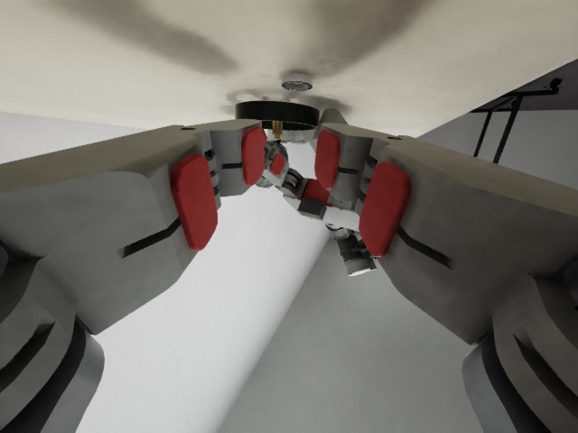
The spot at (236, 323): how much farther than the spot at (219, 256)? 11.4 in.
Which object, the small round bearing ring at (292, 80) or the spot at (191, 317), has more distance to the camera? The spot at (191, 317).
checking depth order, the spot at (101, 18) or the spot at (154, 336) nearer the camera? The spot at (101, 18).
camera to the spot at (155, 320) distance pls 31.1 in.
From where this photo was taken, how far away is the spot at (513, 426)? 1.2 in.
